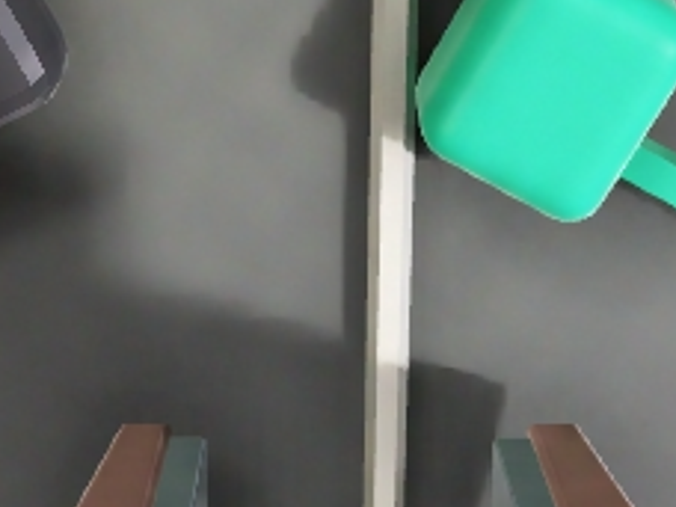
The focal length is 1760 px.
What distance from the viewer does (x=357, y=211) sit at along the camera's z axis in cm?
14.9

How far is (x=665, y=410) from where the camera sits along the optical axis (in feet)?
0.51

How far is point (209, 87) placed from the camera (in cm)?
14.4

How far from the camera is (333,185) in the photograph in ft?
0.48

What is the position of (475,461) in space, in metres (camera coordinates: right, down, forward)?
(0.012, 0.019, 0.158)

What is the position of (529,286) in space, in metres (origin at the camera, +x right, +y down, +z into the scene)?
(0.016, 0.003, 0.151)

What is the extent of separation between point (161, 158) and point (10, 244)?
1.5 centimetres

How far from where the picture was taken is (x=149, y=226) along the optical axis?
14.9 centimetres

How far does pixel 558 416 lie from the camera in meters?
0.16

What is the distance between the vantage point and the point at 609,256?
5.92 inches

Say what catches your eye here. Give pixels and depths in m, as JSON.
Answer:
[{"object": "long thin rod", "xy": [386, 455], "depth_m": 0.154}]

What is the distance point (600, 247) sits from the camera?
15.0cm

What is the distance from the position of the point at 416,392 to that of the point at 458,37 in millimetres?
36

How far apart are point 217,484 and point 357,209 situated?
30mm
